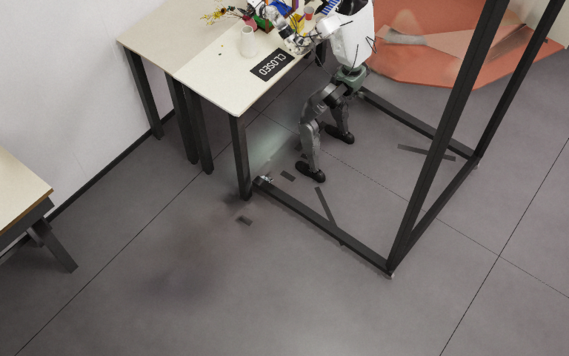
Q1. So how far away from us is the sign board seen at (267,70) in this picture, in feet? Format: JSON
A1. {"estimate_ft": 8.2}

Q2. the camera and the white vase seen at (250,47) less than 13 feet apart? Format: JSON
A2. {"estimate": true}

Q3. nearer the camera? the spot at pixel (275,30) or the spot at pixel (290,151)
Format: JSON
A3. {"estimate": "spot at pixel (275,30)"}

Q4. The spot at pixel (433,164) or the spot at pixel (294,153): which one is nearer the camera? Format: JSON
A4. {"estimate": "spot at pixel (433,164)"}

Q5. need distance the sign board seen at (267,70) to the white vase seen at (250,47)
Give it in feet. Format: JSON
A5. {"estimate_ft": 0.4}

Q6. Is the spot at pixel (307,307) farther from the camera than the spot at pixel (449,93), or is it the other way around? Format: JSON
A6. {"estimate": "spot at pixel (449,93)"}

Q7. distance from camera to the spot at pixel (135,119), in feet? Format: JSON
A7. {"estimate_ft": 10.1}

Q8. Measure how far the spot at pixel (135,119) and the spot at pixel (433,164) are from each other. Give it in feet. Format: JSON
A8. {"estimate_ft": 6.0}

